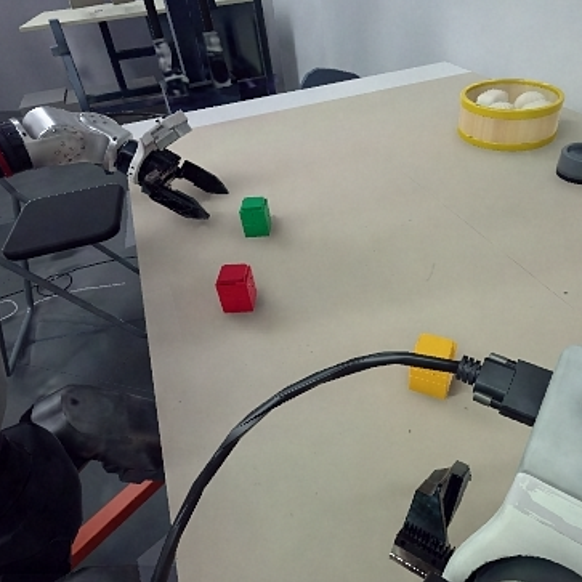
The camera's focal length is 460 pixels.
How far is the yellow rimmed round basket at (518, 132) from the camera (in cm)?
71.1
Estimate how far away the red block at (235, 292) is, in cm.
48.9
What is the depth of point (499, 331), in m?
0.438
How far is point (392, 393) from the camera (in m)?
0.391
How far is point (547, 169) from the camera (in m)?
0.683
